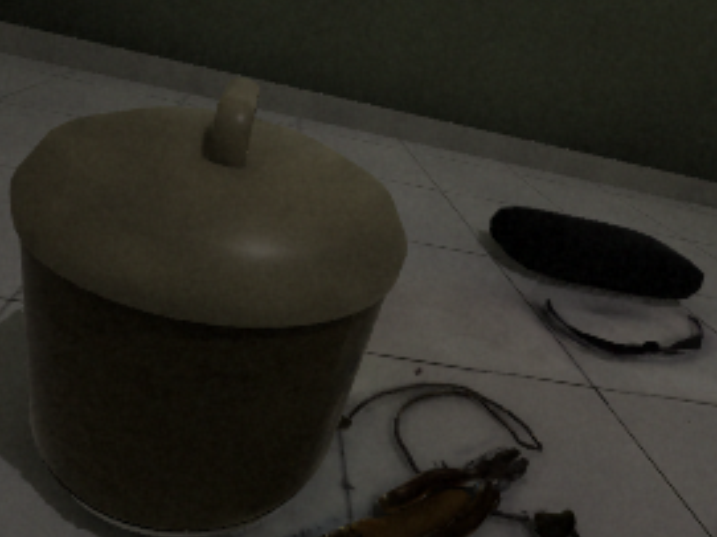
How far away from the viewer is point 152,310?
0.244m

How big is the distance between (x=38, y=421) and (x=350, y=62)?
166.8cm

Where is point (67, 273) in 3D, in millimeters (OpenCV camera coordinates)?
(-163, 2, 245)

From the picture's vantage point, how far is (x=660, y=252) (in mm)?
1119

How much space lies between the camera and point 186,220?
249 millimetres

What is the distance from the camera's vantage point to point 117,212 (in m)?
0.241

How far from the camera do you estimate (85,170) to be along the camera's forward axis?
26.1 cm

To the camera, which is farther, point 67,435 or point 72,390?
point 67,435

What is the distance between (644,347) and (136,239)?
86.0 centimetres

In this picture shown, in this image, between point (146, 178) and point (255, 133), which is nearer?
point (146, 178)

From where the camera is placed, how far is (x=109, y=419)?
0.289 meters

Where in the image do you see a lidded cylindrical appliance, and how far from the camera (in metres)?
[210,234], 0.248 metres

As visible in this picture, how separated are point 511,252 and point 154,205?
90.7 centimetres

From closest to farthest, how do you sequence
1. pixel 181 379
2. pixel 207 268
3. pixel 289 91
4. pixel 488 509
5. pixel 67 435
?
pixel 207 268 < pixel 181 379 < pixel 67 435 < pixel 488 509 < pixel 289 91

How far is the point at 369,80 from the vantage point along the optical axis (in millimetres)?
1797

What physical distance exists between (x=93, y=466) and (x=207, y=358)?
135 mm

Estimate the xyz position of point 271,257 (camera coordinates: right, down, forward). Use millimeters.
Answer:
(-53, -7, 259)

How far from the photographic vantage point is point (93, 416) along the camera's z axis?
0.954 feet
